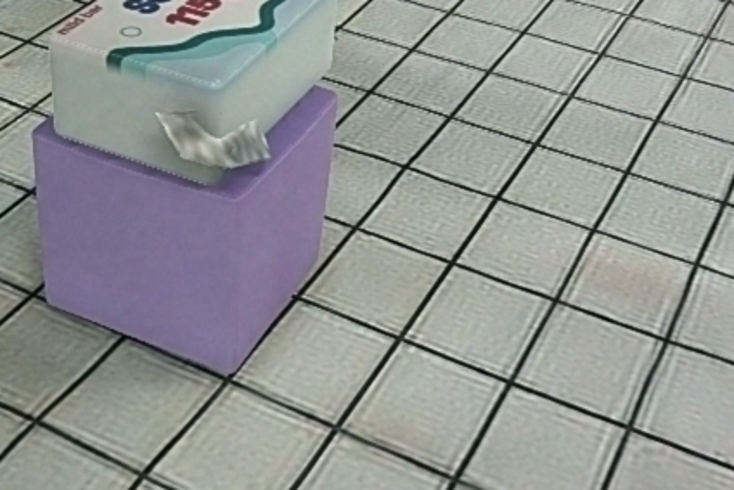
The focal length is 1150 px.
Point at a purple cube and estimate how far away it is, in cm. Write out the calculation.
Location: (101, 234)
Edge pixels: (41, 250), (323, 224)
Size in pixels = √((323 - 41)² + (250 - 224)²) = 283 px
Actual size ≈ 9.3 cm
Distance from the camera = focal length × actual size / size in pixels = 1150 × 9.3 / 283 = 37.8 cm
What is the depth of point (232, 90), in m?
0.301
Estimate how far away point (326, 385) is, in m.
0.352
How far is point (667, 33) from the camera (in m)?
0.548
